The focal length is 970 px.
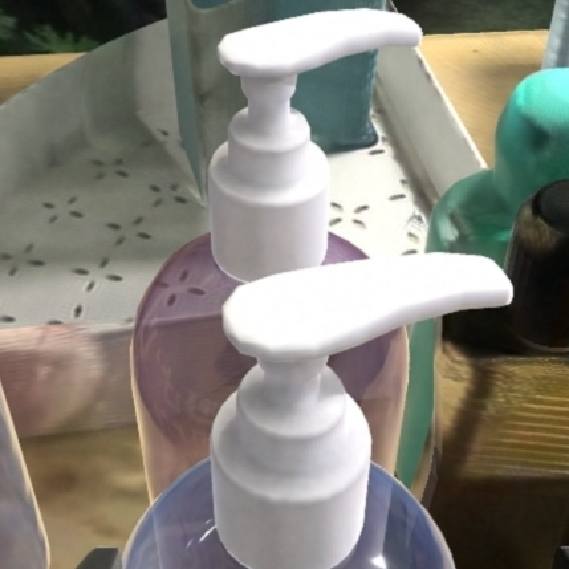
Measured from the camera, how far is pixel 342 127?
48.8 centimetres

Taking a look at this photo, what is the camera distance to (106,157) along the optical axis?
0.489 meters

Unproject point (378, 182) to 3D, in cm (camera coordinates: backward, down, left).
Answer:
(-47.3, -4.9, -4.6)

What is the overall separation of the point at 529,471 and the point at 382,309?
0.168 meters

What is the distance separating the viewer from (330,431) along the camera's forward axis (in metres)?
0.147

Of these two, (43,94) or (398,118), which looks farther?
(398,118)

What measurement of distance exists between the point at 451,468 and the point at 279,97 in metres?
0.144

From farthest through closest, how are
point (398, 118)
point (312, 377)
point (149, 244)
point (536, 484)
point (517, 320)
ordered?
1. point (398, 118)
2. point (149, 244)
3. point (536, 484)
4. point (517, 320)
5. point (312, 377)

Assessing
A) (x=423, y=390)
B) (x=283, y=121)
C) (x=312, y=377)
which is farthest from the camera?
(x=423, y=390)

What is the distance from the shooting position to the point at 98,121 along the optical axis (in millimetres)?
501

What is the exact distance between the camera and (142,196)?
1.523 ft

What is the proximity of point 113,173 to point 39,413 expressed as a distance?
15.4 centimetres

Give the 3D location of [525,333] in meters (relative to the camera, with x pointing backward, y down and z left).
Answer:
(-0.249, 0.013, -0.062)

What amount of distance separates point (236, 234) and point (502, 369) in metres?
0.087

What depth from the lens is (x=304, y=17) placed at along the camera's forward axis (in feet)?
0.646

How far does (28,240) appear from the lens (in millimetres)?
440

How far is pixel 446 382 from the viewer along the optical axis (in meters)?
0.262

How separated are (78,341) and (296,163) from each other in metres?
0.164

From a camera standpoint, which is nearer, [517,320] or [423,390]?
[517,320]

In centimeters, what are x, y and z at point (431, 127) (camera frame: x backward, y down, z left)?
(-46.7, -7.5, -7.0)

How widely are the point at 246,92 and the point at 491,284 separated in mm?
74

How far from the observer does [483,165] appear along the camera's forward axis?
410 mm

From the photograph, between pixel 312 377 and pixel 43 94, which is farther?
pixel 43 94
